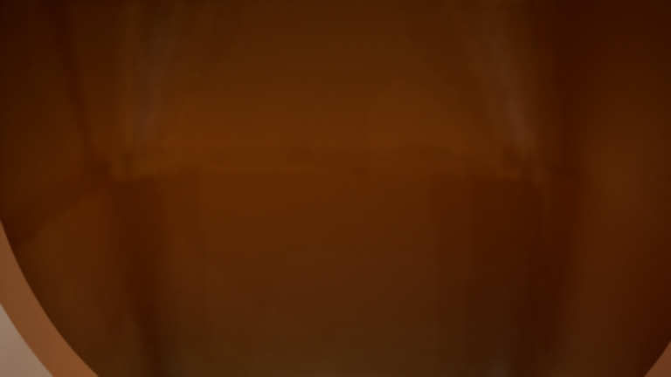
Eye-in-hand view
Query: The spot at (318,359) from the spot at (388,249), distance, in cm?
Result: around 2.4 cm
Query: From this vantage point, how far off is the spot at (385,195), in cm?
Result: around 7.9 cm
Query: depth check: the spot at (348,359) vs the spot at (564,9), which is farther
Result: the spot at (348,359)
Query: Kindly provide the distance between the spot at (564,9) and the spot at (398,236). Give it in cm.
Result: around 3.8 cm
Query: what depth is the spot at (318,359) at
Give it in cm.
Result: around 9.2 cm
